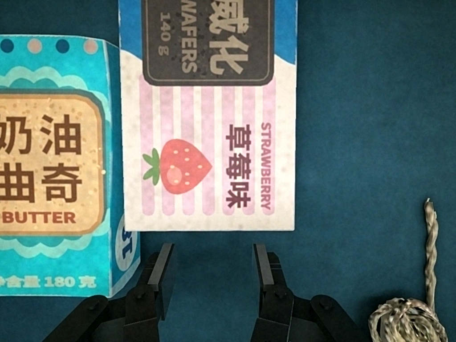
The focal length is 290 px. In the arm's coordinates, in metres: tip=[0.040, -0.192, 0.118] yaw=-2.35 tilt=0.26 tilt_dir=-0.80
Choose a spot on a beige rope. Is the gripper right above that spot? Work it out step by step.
Beige rope: pixel (433, 234)
Where the gripper would land: (216, 239)
Gap right in the picture: about 0.155 m
Gap up in the picture: about 0.005 m
Picture right, in the arm's axes = (cos(yaw), sin(yaw)) = (cos(-2.35), sin(-2.35)) = (-0.703, -0.711)
Picture up, in the arm's axes = (-sin(yaw), cos(yaw)) = (0.711, -0.703)
Move = gap right * picture right + gap up * picture up = 0.155 * (-0.703, -0.711) + 0.005 * (0.711, -0.703) = (-0.105, -0.114) m
New position = tip + move = (0.040, -0.192) + (-0.105, -0.114) = (-0.065, -0.306) m
Length of the move = sqrt((-0.105)^2 + (-0.114)^2) = 0.155 m
Lined up (within 0.02 m)? 0.155 >= 0.02, so no
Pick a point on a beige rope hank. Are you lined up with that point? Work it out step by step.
Beige rope hank: pixel (416, 323)
Where the gripper would land: (216, 239)
Gap right in the picture: about 0.135 m
Gap up in the picture: about -0.051 m
Picture right, in the arm's axes = (cos(yaw), sin(yaw)) = (cos(-2.35), sin(-2.35)) = (-0.703, -0.711)
Picture up, in the arm's axes = (-sin(yaw), cos(yaw)) = (0.711, -0.703)
Move = gap right * picture right + gap up * picture up = 0.135 * (-0.703, -0.711) + (-0.051) * (0.711, -0.703) = (-0.131, -0.060) m
New position = tip + move = (0.040, -0.192) + (-0.131, -0.060) = (-0.091, -0.252) m
Length of the move = sqrt((-0.131)^2 + (-0.060)^2) = 0.144 m
Lined up (within 0.02 m)? 0.144 >= 0.02, so no
